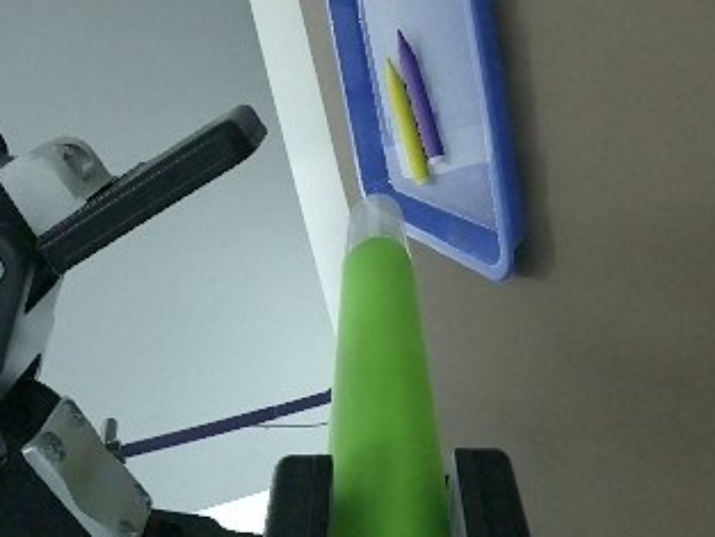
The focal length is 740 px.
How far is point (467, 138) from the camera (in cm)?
60.2
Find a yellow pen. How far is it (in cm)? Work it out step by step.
Pixel: (419, 163)
Opposite edges: (387, 57), (424, 184)
Size in the image = sqrt((424 - 387)^2 + (184 - 57)^2) = 132 px
Real size ≈ 12.7 cm
Depth = focal length * real size / size in the image = 740 * 12.7 / 132 = 71.2 cm
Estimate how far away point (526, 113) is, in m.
0.507
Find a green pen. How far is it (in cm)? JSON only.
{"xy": [396, 508], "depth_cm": 7.4}
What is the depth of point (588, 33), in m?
0.415
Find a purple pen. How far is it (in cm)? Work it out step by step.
Pixel: (410, 65)
Opposite edges: (399, 30), (438, 164)
Size in the image = sqrt((438 - 399)^2 + (164 - 30)^2) = 140 px
Real size ≈ 12.6 cm
Depth = focal length * real size / size in the image = 740 * 12.6 / 140 = 66.6 cm
